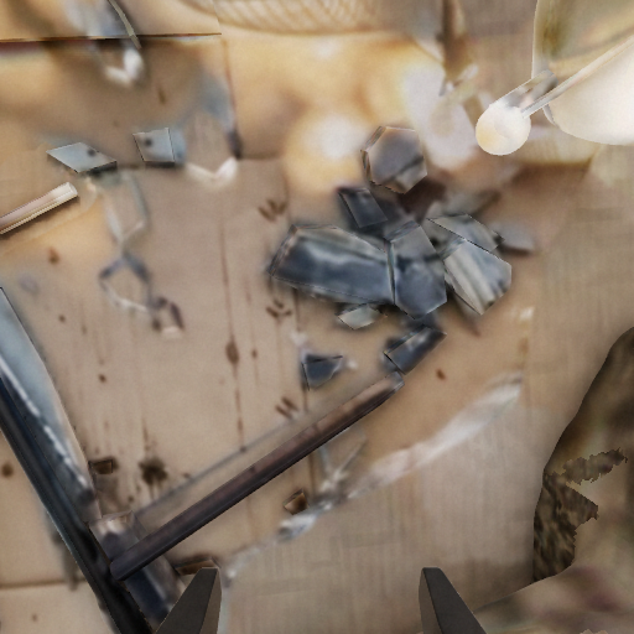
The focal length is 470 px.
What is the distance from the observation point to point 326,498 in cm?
34.2

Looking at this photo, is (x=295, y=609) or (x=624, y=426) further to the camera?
(x=295, y=609)

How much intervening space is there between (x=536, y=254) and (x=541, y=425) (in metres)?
0.126

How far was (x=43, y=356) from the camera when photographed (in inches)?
12.89

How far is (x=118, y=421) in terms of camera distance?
332 millimetres

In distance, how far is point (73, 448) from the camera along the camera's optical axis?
12.72 inches

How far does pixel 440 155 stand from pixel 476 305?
4.32 inches

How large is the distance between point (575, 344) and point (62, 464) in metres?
0.376

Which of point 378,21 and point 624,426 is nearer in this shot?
point 624,426

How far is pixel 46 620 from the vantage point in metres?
0.333

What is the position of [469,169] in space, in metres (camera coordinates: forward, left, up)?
(0.334, -0.109, 0.106)

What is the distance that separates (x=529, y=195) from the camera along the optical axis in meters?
0.337

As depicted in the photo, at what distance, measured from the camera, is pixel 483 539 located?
1.141ft

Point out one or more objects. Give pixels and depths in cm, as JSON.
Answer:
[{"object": "blue-grey blade", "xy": [27, 363], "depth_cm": 32.1}, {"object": "long dark bar", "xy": [221, 497], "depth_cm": 31.2}, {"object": "blue-grey angular fragment", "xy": [346, 274], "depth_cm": 31.9}]

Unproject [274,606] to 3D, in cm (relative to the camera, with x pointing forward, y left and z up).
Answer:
(34.2, 3.1, -21.2)

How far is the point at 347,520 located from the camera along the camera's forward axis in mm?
343

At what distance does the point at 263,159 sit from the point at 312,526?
26.7cm
